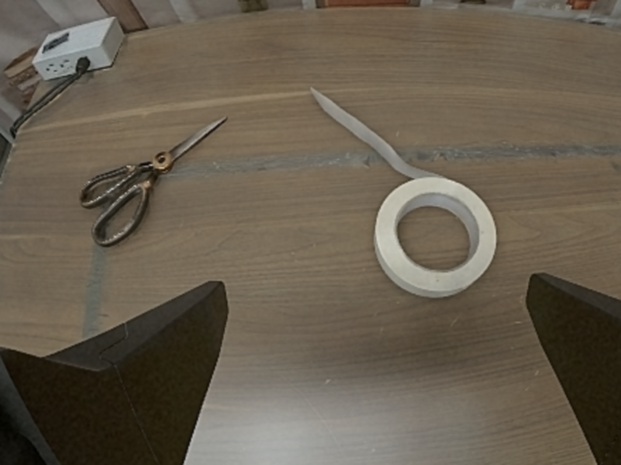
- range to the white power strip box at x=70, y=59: 50 cm
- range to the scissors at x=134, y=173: 43 cm
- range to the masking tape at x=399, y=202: 38 cm
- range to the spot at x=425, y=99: 45 cm
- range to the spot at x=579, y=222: 38 cm
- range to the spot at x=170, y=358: 8 cm
